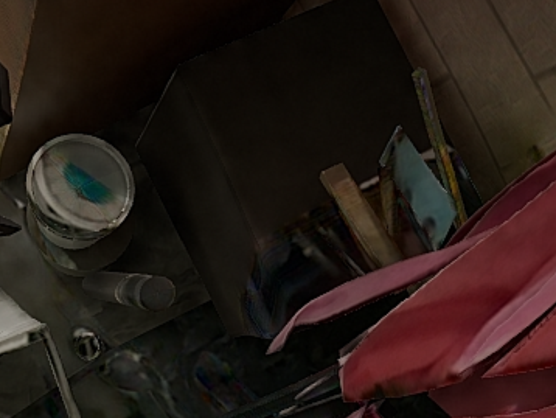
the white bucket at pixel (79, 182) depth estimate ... 4.0ft
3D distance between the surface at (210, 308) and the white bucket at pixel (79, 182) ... 1.6ft
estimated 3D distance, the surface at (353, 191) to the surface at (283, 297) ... 0.5ft
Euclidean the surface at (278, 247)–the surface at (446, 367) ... 1.4ft
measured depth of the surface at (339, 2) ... 4.2ft
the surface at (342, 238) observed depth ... 4.0ft
